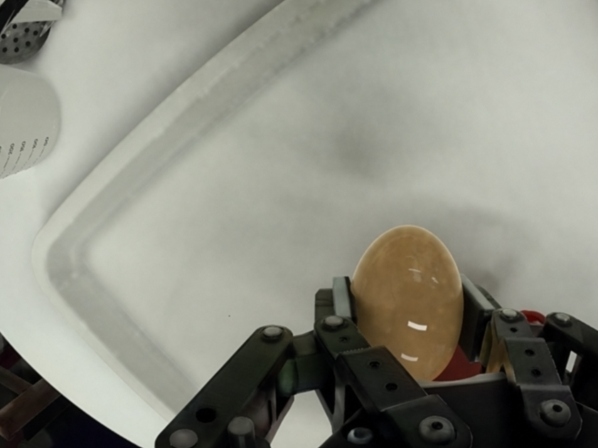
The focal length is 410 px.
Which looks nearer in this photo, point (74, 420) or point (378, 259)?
point (378, 259)

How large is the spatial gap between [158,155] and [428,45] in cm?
16.4

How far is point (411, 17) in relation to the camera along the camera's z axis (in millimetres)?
200

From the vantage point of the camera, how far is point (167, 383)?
0.836ft

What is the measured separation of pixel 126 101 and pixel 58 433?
111.8 centimetres

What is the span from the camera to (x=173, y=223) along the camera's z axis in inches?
9.38

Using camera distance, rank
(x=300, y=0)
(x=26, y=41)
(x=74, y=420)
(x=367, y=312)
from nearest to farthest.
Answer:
(x=367, y=312) → (x=300, y=0) → (x=26, y=41) → (x=74, y=420)

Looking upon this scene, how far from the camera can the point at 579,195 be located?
0.22 metres

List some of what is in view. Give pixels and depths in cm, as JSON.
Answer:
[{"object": "chair", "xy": [16, 416], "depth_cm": 50.9}]

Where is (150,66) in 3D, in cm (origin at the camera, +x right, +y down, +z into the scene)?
(-8.9, -9.4, 21.9)

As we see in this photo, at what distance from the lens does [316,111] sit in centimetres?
21.7

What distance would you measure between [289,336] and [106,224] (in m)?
0.18

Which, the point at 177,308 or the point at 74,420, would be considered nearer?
the point at 177,308

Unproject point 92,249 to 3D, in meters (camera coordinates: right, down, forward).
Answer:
(-0.138, 0.018, 0.246)

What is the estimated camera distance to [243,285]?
24.6 cm

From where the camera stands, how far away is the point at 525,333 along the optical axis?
106mm

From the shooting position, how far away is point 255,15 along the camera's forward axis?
20.9 centimetres

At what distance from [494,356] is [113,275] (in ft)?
0.76
